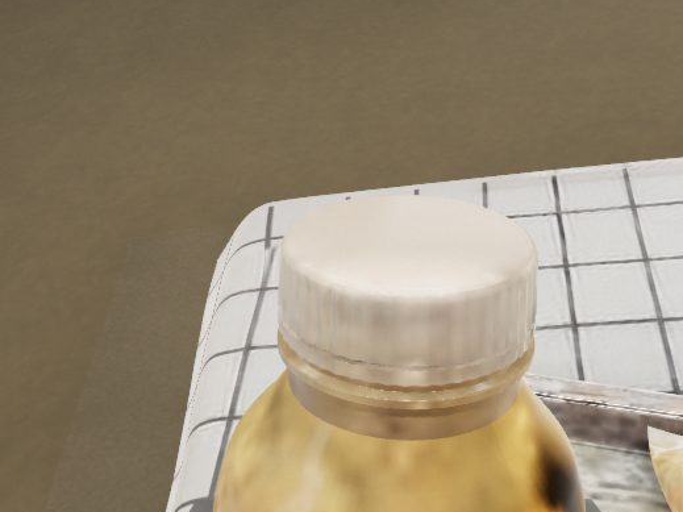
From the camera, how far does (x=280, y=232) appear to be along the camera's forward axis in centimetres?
58.2

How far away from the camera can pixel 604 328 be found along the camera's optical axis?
47.1 cm

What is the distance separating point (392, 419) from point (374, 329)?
15mm

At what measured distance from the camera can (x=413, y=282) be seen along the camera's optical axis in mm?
144

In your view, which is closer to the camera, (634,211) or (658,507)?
(658,507)

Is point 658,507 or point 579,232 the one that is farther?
point 579,232

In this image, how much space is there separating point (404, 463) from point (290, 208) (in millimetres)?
456

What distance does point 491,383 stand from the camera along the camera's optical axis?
0.150 m

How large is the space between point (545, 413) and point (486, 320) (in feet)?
0.110

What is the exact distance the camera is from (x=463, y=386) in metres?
0.149

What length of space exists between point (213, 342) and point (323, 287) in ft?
1.231

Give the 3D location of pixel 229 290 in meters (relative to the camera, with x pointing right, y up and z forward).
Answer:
(-0.058, -0.018, 0.547)

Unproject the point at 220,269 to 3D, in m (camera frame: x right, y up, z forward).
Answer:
(-0.072, -0.008, 0.623)

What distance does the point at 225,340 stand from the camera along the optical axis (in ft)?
1.675

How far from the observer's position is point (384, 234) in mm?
159

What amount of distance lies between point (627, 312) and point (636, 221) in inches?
2.93

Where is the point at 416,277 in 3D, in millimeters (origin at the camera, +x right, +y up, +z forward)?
(10, -3, 145)

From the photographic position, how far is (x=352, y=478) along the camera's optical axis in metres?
0.151

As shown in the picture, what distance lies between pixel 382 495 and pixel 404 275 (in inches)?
1.27

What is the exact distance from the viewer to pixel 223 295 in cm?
55.0
